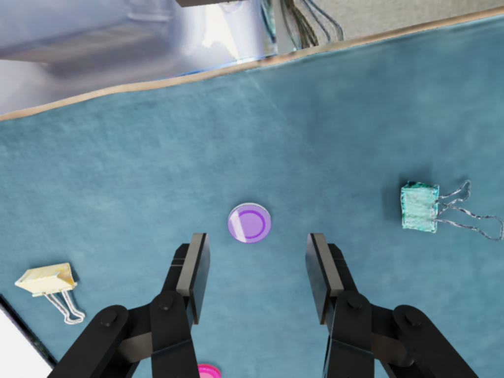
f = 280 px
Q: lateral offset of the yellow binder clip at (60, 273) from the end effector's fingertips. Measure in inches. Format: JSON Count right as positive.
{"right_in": -5.8}
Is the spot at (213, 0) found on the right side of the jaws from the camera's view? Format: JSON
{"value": false}
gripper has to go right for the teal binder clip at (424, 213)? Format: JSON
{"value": true}
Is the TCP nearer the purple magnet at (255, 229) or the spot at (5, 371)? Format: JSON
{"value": "purple magnet at (255, 229)"}
